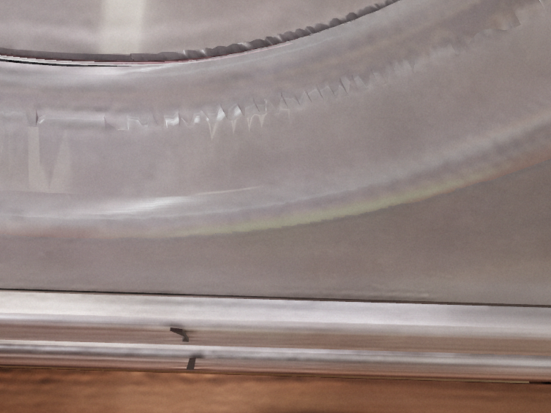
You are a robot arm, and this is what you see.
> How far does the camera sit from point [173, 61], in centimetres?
Approximately 20 cm.
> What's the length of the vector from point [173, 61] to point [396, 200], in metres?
Approximately 0.06 m.
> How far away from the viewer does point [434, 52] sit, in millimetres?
Approximately 189 mm.
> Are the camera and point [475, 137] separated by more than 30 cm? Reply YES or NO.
NO.
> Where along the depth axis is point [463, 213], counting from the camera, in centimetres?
Approximately 20 cm.
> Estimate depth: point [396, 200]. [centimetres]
Approximately 19 cm.
